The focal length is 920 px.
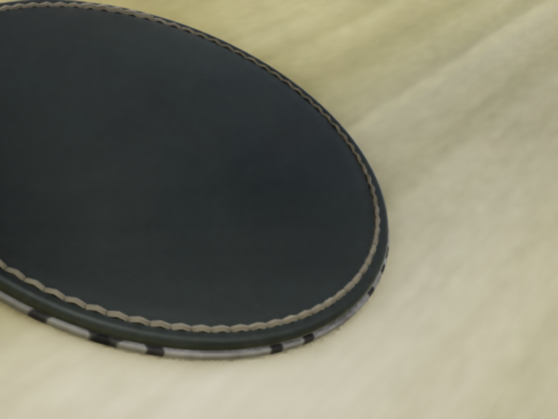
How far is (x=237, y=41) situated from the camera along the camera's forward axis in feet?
0.789

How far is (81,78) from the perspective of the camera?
0.639 feet

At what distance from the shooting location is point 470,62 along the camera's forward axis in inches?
11.17

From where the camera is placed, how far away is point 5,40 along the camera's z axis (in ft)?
0.639

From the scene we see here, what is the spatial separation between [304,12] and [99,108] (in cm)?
9.8

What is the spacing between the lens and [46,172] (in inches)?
6.62

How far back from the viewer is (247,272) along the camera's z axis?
16.8 centimetres

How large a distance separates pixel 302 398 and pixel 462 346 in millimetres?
41

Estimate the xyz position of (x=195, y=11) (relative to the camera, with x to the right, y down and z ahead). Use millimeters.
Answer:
(-22, -53, 245)

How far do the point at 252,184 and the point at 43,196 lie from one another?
45mm

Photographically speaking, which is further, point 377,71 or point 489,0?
point 489,0

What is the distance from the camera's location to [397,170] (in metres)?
0.221

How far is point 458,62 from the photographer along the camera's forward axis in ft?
0.921

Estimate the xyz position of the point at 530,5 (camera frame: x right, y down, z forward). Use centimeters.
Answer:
(9.2, -7.4, 34.1)

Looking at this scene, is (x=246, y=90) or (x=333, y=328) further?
(x=246, y=90)

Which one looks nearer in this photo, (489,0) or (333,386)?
(333,386)
